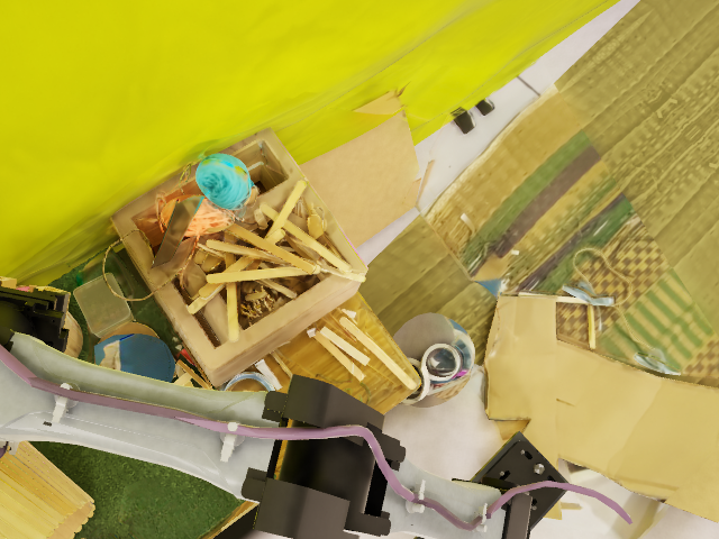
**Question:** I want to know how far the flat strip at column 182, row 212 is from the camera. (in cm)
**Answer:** 78.8 centimetres

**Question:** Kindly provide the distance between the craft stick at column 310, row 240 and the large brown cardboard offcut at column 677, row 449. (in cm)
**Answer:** 65.9 centimetres

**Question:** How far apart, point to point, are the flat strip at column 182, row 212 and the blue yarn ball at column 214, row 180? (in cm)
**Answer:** 4.7 centimetres

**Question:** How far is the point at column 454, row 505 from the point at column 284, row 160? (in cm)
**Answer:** 40.0 centimetres

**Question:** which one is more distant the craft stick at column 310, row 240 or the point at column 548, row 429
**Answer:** the point at column 548, row 429

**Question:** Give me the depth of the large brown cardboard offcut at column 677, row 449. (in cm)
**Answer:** 114.9 centimetres

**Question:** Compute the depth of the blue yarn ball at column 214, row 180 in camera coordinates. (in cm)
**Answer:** 77.5 centimetres

